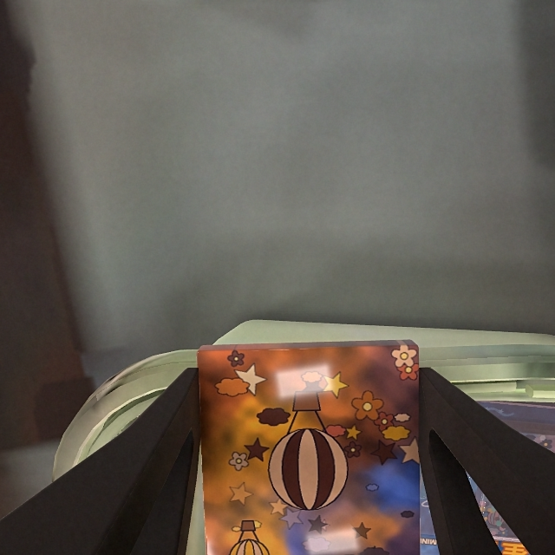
Operator: Need the farther of the point at x=127, y=70 and the point at x=385, y=380 from the camera.
a. the point at x=127, y=70 b. the point at x=385, y=380
Robot: a.
Operator: Judging from the image, how far is the point at x=385, y=380 from the point at x=59, y=66?
a. 109.8 in b. 12.1 in c. 25.3 in d. 52.7 in
Robot: b.
Operator: Estimate the distance that separates the point at x=3, y=197 and the point at x=39, y=377.
a. 9.8 in b. 5.0 in
Robot: b.
Operator: Please tell me the depth of the point at x=3, y=197 as seen from the camera.
a. 13.5 in b. 18.9 in
Robot: a.
Operator: What is the distance between the camera and the point at x=146, y=243?
a. 26.7 in b. 6.9 in c. 13.6 in d. 3.5 in
Robot: c.
Operator: What is the distance between the camera and the point at x=173, y=69?
a. 12.9 in b. 18.2 in
Robot: a.
Operator: What depth would a depth sensor at the camera report for the point at x=59, y=66?
a. 12.9 in b. 19.6 in
Robot: a.
